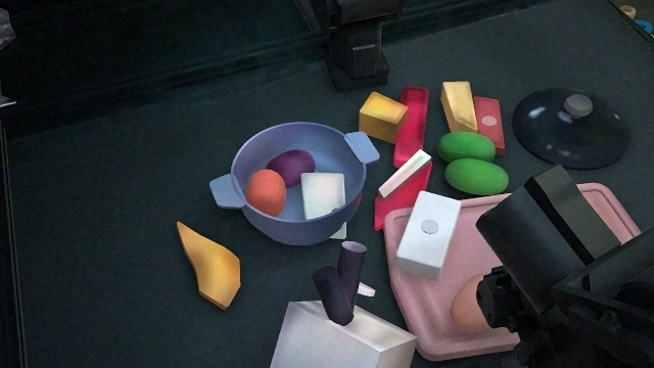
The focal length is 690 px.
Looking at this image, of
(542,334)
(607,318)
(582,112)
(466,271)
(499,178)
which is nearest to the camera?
(607,318)

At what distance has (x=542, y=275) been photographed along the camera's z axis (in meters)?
0.36

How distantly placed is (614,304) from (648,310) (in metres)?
0.02

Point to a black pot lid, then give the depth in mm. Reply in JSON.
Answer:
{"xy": [553, 125], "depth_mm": 710}

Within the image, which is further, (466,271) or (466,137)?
(466,137)

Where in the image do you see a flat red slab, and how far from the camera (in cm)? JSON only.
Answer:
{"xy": [401, 184], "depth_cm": 66.9}

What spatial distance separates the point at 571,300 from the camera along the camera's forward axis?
1.068 feet

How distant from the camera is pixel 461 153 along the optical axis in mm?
677

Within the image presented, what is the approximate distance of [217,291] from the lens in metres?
0.59

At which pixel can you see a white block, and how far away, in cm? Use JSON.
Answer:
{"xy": [431, 248], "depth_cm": 59.4}

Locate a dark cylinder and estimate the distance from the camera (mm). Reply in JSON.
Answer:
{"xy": [349, 275], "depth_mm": 443}

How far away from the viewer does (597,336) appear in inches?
12.17

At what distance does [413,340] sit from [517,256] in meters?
0.14

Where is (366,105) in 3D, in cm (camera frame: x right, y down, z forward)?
(4.1, -8.1, 71.7)

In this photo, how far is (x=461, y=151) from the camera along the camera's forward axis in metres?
0.68

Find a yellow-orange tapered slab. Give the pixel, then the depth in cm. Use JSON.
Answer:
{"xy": [217, 279], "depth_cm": 59.8}

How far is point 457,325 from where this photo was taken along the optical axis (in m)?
0.55

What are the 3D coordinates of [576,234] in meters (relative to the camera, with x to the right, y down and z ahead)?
(0.126, 0.025, 0.350)

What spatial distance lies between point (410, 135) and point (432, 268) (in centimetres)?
17.4

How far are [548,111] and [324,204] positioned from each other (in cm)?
26.6

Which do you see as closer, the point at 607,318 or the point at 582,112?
the point at 607,318

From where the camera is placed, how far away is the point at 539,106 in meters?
0.73
